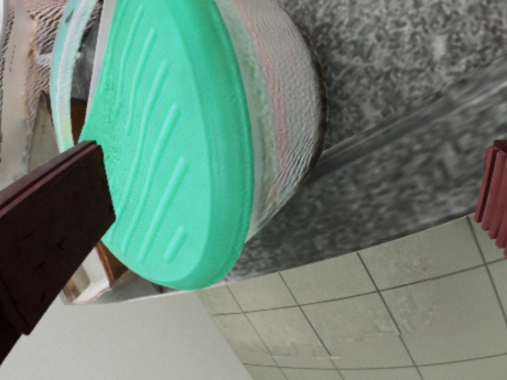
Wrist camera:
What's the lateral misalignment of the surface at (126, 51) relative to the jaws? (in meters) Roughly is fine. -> 0.06 meters left, approximately.
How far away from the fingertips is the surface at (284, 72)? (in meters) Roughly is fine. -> Roughly 0.07 meters.
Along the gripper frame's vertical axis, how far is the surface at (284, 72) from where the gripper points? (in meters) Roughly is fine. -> You'd move 0.02 meters up.
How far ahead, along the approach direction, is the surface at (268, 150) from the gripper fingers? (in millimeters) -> 48 millimeters in the pointing direction.
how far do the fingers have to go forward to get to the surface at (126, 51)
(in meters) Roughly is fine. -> 0.05 meters forward.
